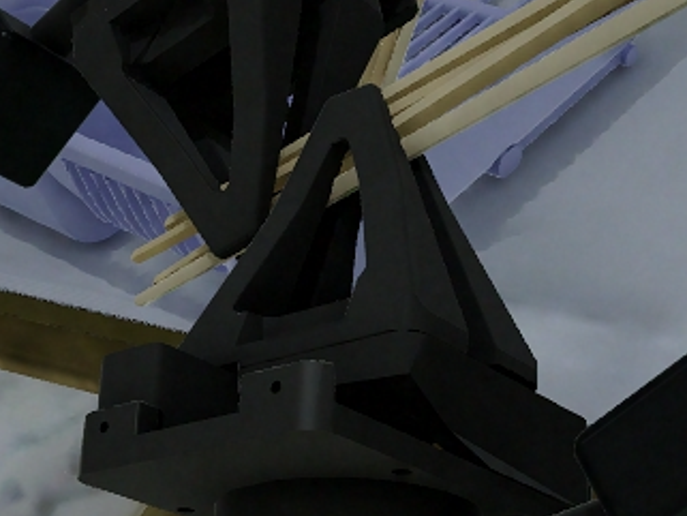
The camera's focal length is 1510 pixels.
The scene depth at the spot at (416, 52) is 87.1 cm.
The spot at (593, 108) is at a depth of 80.4 cm.
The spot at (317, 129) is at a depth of 35.5 cm.
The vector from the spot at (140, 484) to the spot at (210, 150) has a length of 12.0 cm.
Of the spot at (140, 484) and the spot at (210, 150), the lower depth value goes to the spot at (140, 484).
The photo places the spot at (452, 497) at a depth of 30.0 cm.
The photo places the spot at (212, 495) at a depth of 30.9 cm.
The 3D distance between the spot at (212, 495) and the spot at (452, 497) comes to 4.9 cm.
